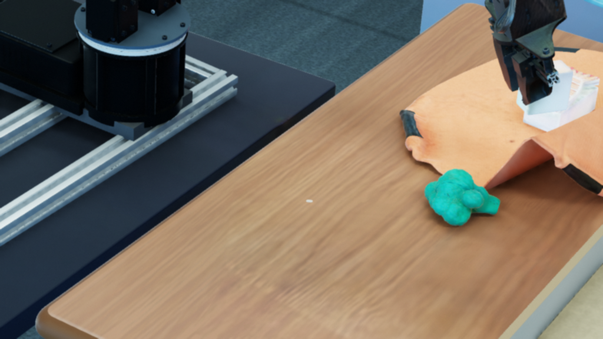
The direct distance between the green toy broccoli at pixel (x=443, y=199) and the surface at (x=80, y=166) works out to 0.3 m.
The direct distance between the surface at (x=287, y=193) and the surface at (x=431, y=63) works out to 0.3 m.
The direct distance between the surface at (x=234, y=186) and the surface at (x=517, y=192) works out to 0.2 m.
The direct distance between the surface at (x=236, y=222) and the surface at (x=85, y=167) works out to 0.2 m.
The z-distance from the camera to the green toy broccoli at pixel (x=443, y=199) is 1.3 m.
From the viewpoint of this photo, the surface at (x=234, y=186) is 1.4 m away.
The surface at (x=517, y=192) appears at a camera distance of 1.4 m.
